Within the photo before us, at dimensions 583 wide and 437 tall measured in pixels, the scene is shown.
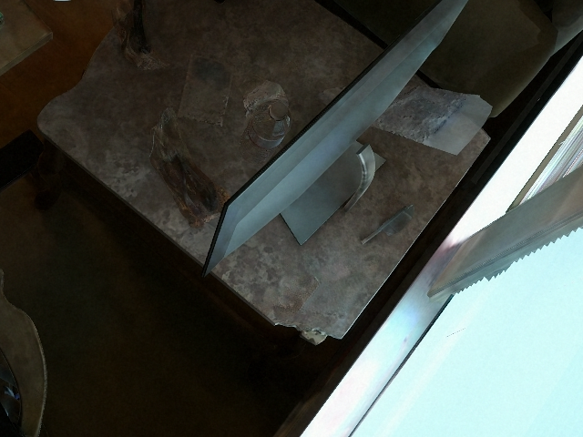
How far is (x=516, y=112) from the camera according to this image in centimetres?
255.2

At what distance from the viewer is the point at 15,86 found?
7.495 feet

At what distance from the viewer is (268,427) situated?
220.9 cm

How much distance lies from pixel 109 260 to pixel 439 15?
1.046 meters

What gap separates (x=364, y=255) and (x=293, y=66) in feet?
1.236

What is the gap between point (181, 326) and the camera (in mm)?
2225

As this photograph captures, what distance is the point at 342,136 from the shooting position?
5.077 feet

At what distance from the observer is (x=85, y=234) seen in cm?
223.0

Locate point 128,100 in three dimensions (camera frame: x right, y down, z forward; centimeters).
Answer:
(-28.7, -20.8, 175.4)

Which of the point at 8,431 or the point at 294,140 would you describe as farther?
the point at 8,431

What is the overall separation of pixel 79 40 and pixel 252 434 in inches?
39.46

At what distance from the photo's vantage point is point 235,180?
1.759 m

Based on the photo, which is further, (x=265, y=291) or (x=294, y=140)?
(x=265, y=291)

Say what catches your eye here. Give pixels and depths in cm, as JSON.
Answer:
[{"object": "flat clear packet", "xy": [199, 98], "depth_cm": 177.2}, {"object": "crumpled translucent plastic sheet", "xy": [409, 119], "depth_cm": 184.4}, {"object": "crumpled transparent plastic bag", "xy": [165, 146], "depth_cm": 169.9}, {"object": "monitor", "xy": [326, 152], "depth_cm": 153.8}, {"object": "clear plastic bottle", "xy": [260, 150], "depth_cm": 169.5}]

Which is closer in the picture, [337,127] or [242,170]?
[337,127]

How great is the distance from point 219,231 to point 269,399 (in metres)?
0.943

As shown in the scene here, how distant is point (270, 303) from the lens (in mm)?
1714

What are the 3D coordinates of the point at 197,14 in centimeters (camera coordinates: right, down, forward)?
(-17.3, -37.6, 182.8)
